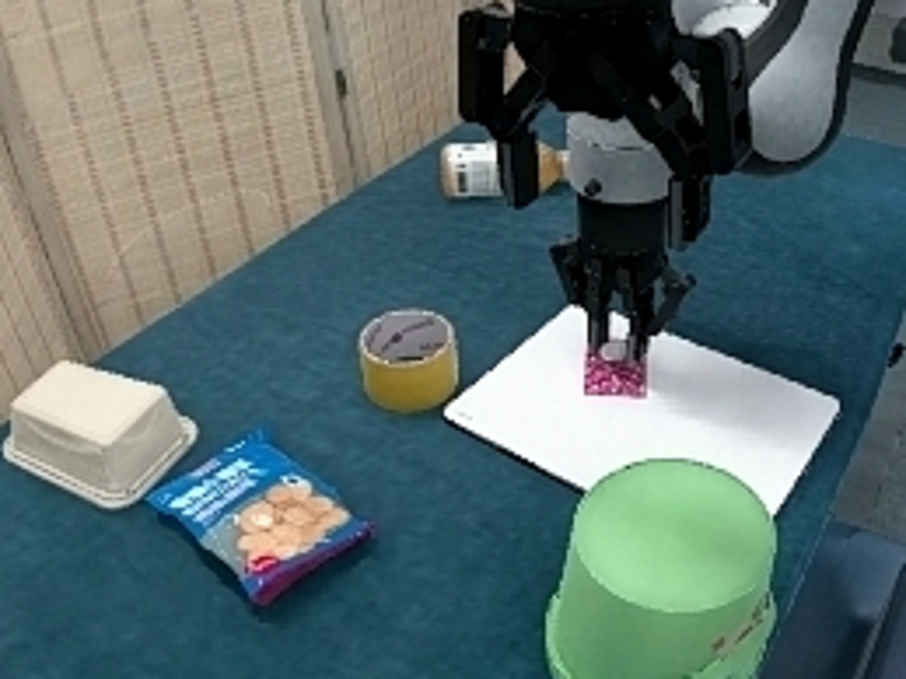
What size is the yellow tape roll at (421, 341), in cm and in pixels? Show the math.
True size: about 8.0 cm
Edge pixels: (362, 367), (454, 354)
Size in pixels = sqrt((454 - 362)^2 + (367 - 354)^2) = 93 px
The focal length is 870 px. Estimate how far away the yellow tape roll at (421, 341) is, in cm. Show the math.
Depth = focal length * true size / size in pixels = 870 * 8.0 / 93 = 74.8 cm
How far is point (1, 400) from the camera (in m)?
0.970
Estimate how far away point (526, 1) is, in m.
0.346
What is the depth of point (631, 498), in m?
0.495
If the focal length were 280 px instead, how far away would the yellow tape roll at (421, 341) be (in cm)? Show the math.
Depth = focal length * true size / size in pixels = 280 * 8.0 / 93 = 24.1 cm
